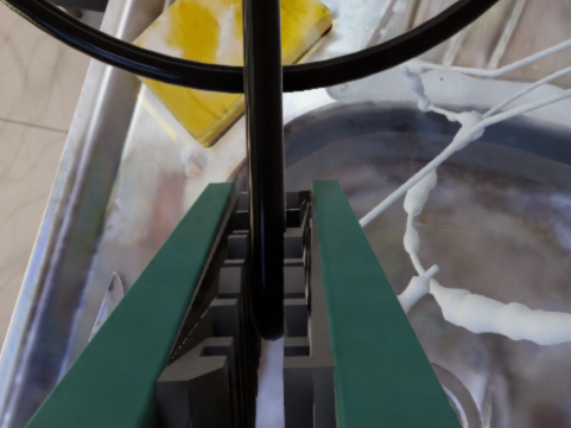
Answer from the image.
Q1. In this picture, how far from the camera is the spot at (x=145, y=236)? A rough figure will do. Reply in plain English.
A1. The depth at the spot at (x=145, y=236) is 31 cm.

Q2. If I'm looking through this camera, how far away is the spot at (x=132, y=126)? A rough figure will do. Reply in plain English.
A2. The estimated depth of the spot at (x=132, y=126) from the camera is 32 cm.

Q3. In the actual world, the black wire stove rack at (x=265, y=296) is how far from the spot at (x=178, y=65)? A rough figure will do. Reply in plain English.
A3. Straight-line distance, the black wire stove rack at (x=265, y=296) to the spot at (x=178, y=65): 5 cm.

